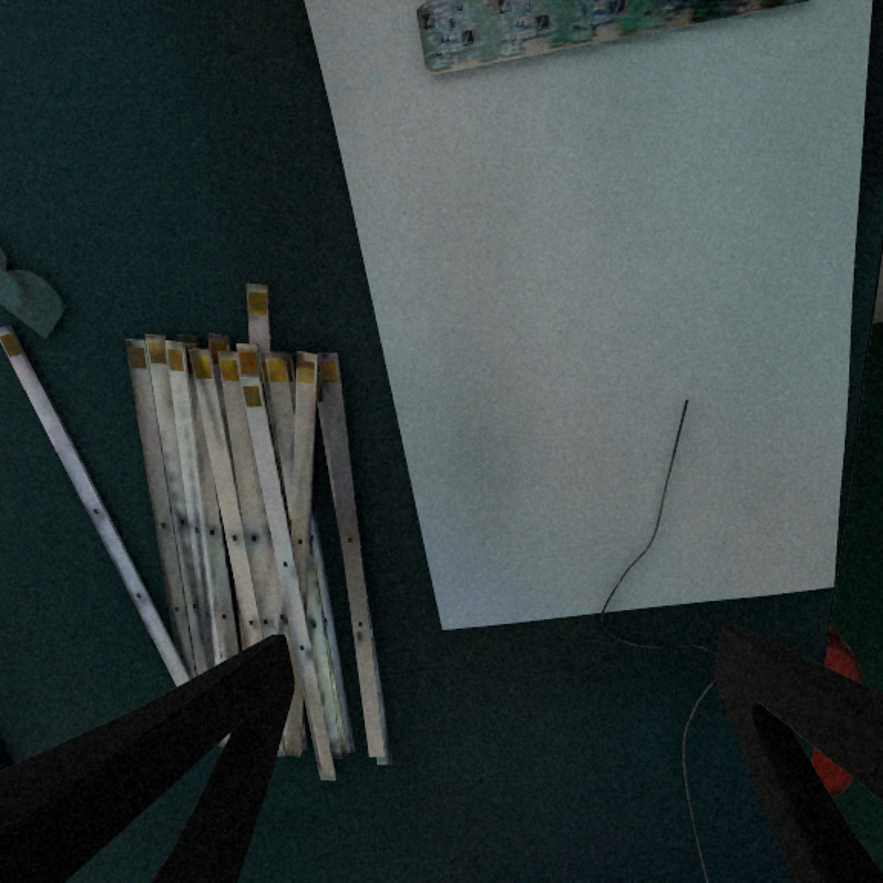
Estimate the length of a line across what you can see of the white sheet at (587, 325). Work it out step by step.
True span ≈ 25.0 cm
Edge pixels: (587, 45), (587, 614)
Apparent span = 614 - 45 = 569 px
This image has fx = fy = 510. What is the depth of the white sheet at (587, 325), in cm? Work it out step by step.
Depth = focal length · true span / apparent span = 510 · 25.0 / 569 = 22.4 cm
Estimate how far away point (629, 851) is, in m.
0.329
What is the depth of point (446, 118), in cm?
20.0
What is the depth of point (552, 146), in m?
0.202
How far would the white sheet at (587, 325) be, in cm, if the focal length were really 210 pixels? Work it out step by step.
Depth = focal length · true span / apparent span = 210 · 25.0 / 569 = 9.2 cm
